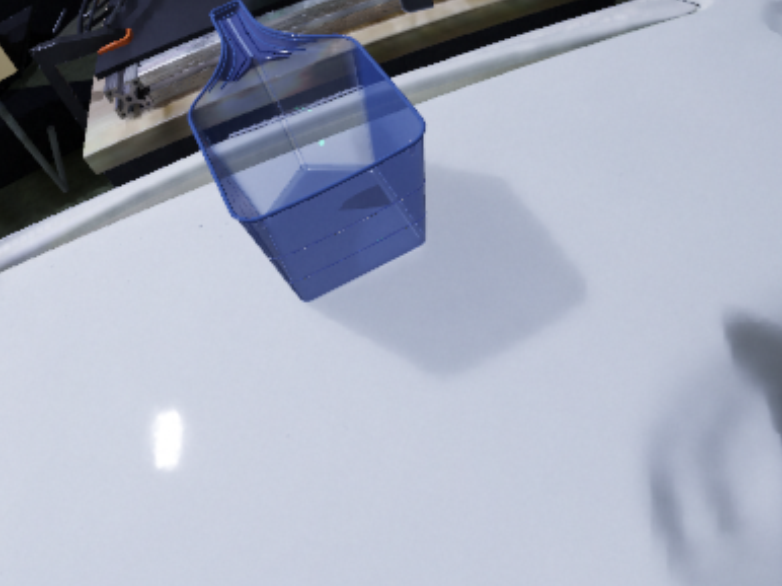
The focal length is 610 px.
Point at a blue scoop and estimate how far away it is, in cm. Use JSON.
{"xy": [355, 151], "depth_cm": 25.8}
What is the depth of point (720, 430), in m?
0.158
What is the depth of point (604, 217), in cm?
21.8
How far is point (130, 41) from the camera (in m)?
0.576
